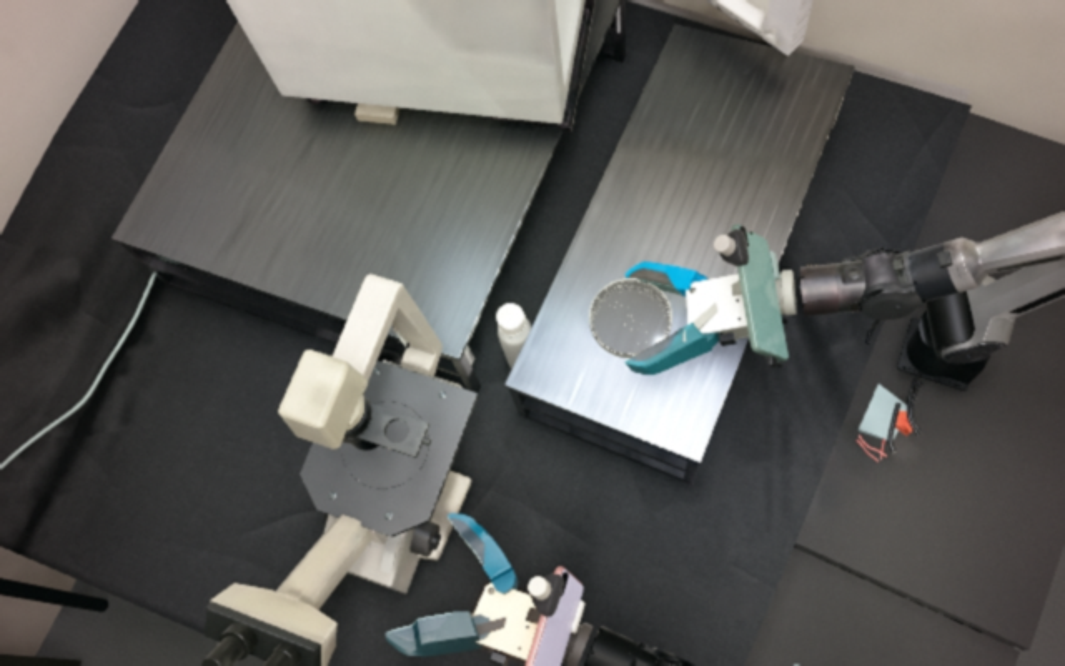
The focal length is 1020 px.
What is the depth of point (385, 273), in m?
1.342
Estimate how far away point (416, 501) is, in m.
1.216
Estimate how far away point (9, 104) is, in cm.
153.8
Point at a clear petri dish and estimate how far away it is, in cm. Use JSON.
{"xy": [614, 318], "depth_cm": 124.2}
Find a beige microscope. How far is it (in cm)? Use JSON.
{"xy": [388, 501], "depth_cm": 121.9}
